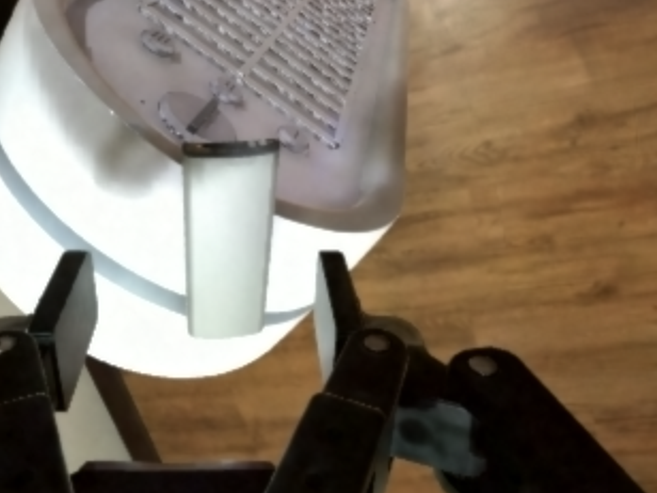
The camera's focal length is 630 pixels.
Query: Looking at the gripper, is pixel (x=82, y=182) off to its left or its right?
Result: Left
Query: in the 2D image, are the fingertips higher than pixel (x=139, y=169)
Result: No
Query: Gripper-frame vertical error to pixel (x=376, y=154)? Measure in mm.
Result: 29 millimetres down
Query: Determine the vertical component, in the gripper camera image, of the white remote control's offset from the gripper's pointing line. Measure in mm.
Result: 33 millimetres down
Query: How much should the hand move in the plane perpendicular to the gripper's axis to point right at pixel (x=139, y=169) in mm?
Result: 25 millimetres to the left; 8 millimetres up
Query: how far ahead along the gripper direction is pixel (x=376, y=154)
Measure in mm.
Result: 179 millimetres
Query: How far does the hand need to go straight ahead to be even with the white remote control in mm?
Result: 55 millimetres
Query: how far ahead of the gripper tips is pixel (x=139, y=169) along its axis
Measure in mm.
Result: 60 millimetres
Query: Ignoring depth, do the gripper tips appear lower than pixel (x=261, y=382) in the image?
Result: No
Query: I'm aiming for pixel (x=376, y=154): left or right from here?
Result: Right
